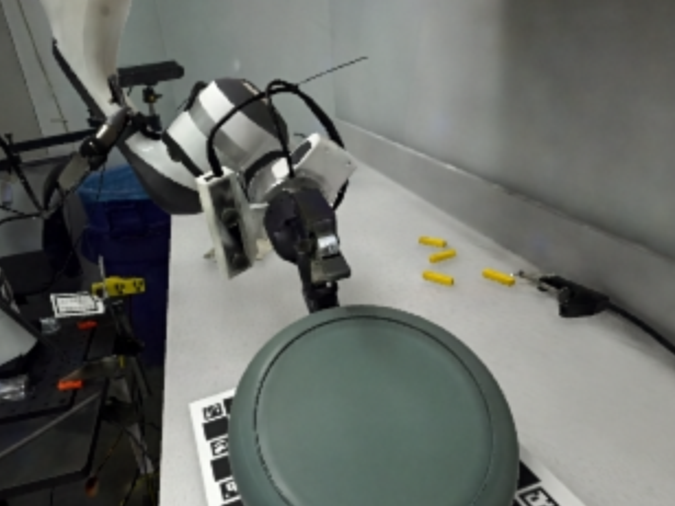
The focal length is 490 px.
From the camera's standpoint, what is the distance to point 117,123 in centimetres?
37.0

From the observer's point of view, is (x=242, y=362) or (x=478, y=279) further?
(x=478, y=279)

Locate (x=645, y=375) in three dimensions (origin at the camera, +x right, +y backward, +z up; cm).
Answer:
(34.3, -61.7, -14.3)

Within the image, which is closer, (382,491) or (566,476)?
(382,491)

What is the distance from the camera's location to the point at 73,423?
2.186ft

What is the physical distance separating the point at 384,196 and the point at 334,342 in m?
0.903

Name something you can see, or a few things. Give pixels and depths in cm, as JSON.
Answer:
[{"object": "black clip", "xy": [566, 292], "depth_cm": 76.1}, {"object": "plate", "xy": [393, 465], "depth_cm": 38.5}]

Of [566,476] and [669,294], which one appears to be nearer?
[566,476]

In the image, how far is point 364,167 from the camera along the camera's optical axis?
160.5 centimetres

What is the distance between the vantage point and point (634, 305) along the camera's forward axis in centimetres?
71.0

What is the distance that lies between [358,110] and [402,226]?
69.8cm

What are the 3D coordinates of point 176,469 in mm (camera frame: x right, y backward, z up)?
(-172, -487, -231)

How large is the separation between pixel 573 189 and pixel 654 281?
7.40 inches

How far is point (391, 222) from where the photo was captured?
1.136 metres

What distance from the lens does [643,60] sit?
67.1 cm

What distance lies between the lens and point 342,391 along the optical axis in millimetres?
421

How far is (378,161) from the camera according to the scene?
1.530 meters

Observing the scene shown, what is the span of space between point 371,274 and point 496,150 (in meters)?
0.328
